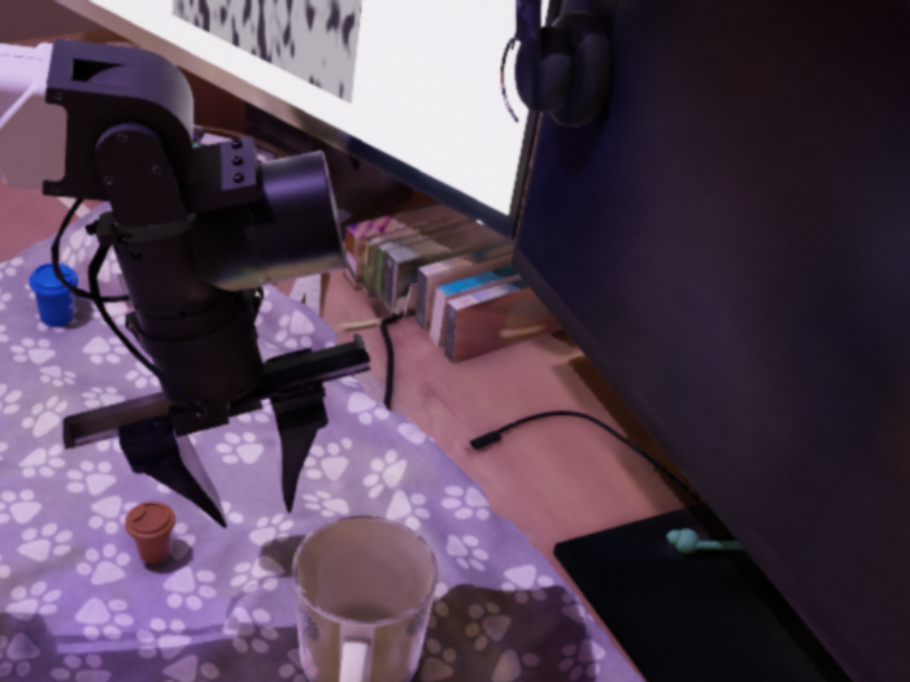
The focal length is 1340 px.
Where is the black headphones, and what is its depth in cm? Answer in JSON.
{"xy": [568, 50], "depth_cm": 86.3}
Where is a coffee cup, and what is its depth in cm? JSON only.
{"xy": [352, 611], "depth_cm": 89.0}
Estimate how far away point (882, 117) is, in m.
0.663
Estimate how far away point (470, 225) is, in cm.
117.5
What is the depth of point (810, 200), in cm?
72.1
